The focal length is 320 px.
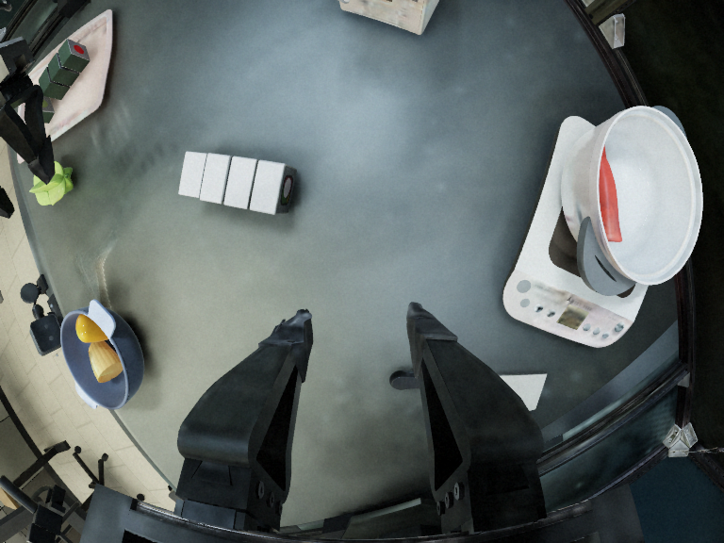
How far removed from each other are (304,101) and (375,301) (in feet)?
0.595

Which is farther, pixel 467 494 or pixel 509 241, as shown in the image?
pixel 509 241

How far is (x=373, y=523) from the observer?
28.3 cm

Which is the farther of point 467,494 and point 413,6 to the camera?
point 413,6

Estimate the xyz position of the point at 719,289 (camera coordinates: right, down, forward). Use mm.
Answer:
(389, 20, 192)

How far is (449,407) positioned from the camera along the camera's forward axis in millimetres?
81

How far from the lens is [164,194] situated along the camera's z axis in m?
0.264

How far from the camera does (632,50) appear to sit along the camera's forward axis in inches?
7.23

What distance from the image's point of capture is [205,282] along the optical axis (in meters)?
0.279

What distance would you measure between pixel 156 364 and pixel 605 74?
57.4 cm

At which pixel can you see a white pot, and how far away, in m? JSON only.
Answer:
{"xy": [657, 209], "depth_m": 0.194}

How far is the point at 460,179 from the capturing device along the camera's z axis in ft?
0.816

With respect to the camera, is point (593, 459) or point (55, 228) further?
point (593, 459)

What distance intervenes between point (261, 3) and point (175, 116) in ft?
0.453

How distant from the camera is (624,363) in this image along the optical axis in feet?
0.897

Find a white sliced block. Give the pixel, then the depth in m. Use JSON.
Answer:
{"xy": [219, 169], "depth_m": 0.220}

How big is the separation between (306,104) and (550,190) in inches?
8.22

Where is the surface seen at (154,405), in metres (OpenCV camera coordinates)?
(-0.258, 0.167, 0.318)

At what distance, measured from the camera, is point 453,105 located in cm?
23.6
